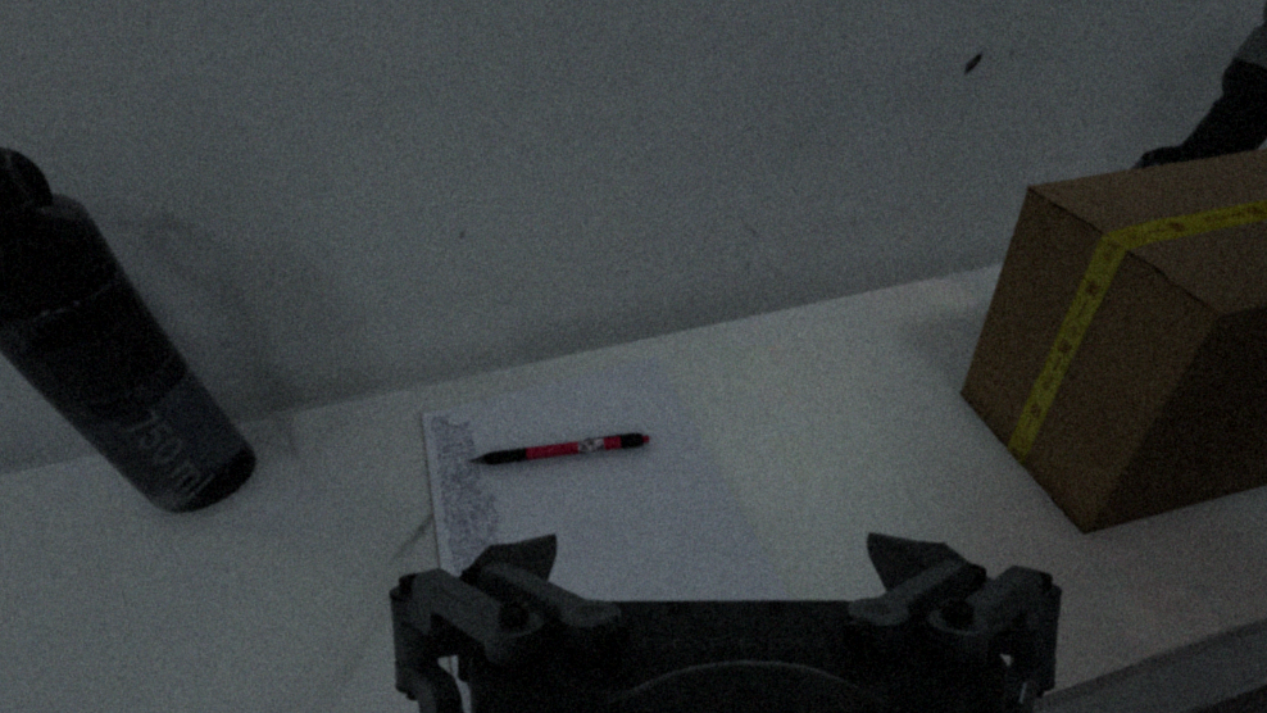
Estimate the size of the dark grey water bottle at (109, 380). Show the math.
Actual span ≈ 16.2 cm
Opposite edges: (59, 310), (201, 508)
Span in the image = sqrt((201 - 59)^2 + (508 - 310)^2) = 244 px
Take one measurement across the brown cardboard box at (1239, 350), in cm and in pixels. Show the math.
Actual span ≈ 22.8 cm
Opposite edges: (1208, 157), (1261, 485)
Span in the image = sqrt((1261 - 1208)^2 + (485 - 157)^2) = 332 px
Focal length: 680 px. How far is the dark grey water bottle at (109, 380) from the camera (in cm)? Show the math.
Distance from the camera = focal length * actual span / span in the image = 680 * 16.2 / 244 = 45.1 cm
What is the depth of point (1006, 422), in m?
0.519
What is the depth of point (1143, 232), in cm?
39.1
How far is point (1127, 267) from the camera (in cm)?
38.4
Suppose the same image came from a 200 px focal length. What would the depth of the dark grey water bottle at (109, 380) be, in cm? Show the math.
Distance from the camera = focal length * actual span / span in the image = 200 * 16.2 / 244 = 13.3 cm
